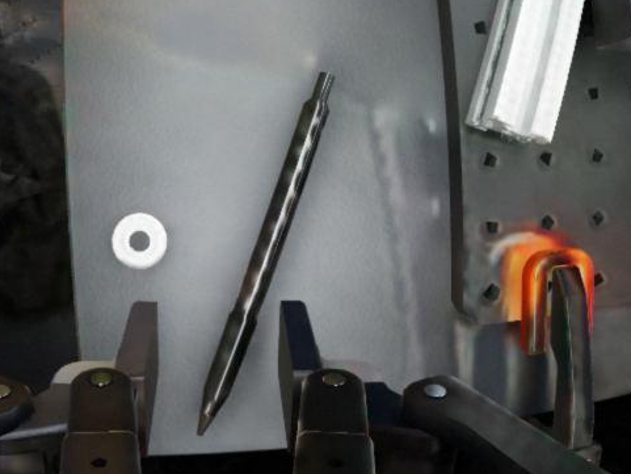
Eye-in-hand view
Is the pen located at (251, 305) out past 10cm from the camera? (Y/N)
Y
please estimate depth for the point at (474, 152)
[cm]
Estimated at 23.9cm.
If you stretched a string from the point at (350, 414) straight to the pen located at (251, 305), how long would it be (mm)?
Best guess: 126mm.
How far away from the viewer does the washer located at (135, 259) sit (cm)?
About 23.1cm.
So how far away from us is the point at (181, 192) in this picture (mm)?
Roughly 234mm from the viewpoint.
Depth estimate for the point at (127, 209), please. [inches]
Close to 9.1in.
